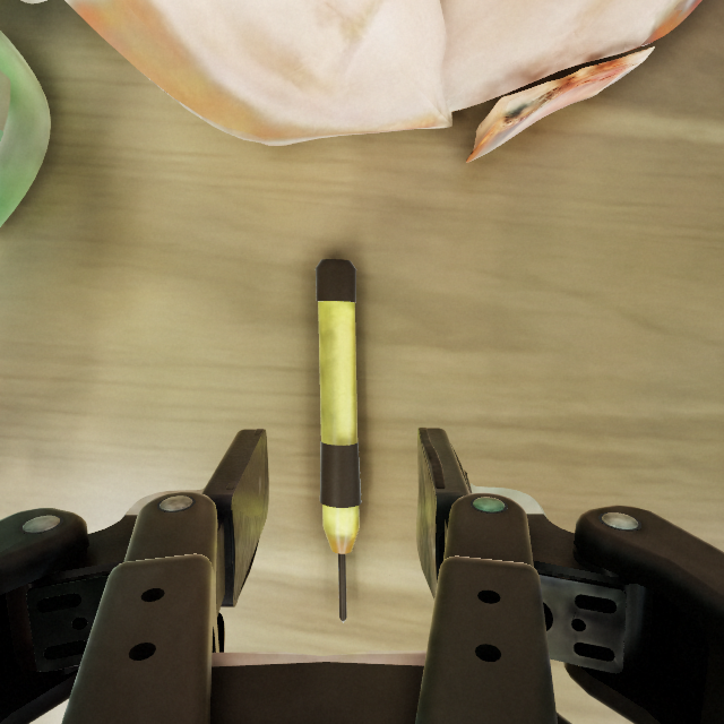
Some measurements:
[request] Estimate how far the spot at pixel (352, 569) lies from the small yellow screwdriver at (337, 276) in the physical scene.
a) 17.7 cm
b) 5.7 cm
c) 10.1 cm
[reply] c
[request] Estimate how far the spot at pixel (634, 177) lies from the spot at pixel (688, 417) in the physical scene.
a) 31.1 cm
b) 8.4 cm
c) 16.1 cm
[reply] b
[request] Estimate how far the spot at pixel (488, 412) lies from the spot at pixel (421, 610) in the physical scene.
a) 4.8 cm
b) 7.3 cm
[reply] b
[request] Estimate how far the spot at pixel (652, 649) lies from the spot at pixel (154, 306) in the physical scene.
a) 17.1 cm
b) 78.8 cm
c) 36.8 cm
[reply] a
